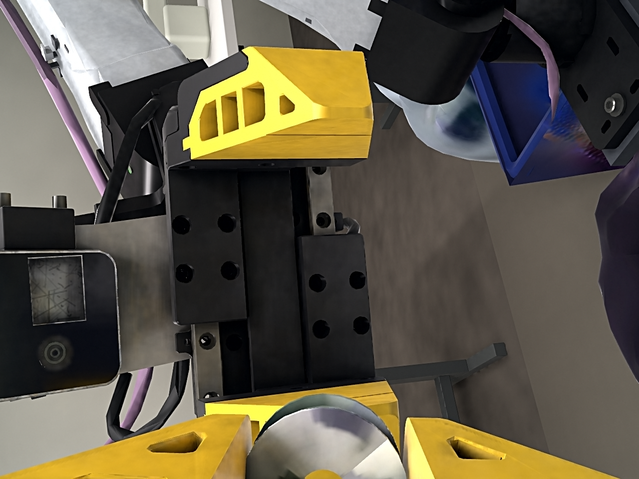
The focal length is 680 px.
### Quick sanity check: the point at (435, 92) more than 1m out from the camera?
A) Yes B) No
B) No

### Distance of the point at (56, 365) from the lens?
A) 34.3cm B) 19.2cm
B) 19.2cm

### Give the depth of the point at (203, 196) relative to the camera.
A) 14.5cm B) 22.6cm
B) 22.6cm

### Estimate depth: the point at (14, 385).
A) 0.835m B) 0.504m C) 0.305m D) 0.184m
D) 0.184m

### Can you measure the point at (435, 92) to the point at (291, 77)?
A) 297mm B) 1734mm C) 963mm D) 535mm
A) 297mm

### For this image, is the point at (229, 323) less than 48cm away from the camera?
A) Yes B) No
A) Yes

